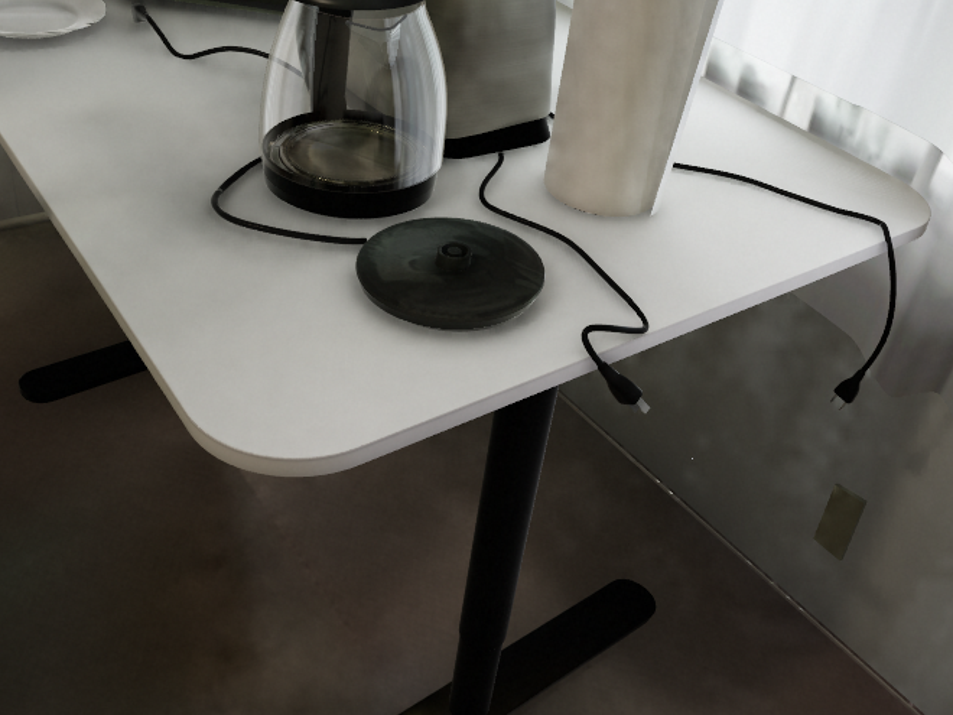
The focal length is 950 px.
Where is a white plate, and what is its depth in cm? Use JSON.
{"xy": [51, 7], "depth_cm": 110.4}
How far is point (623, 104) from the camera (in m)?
0.81
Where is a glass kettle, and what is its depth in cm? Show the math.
Location: (386, 83)
Opposite edges: (265, 71), (447, 89)
Apparent span = sqrt((447 - 265)^2 + (89 - 71)^2) = 183 px
Physical span: about 15.0 cm
Depth = focal length * physical span / apparent span = 950 * 15.0 / 183 = 77.9 cm
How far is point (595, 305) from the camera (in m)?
0.76
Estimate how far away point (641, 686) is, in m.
1.33
